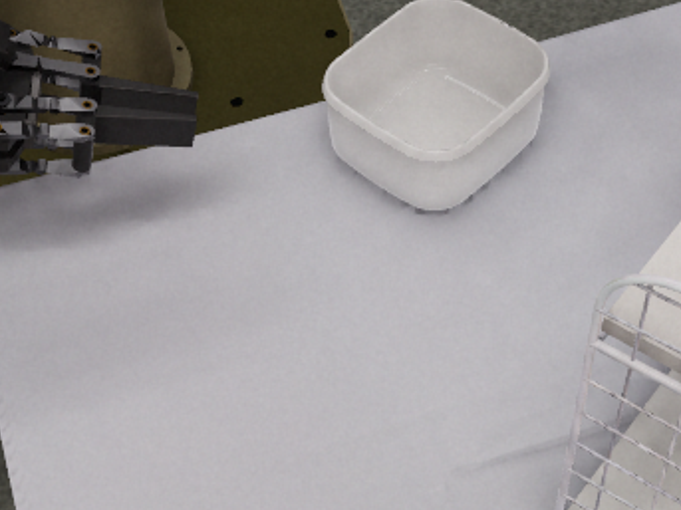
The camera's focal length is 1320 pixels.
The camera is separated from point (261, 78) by 1.3 m.
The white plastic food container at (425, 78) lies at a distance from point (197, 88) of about 0.4 m.
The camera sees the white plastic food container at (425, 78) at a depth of 0.9 m.
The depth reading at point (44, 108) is 0.7 m.
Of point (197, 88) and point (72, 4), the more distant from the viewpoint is point (197, 88).
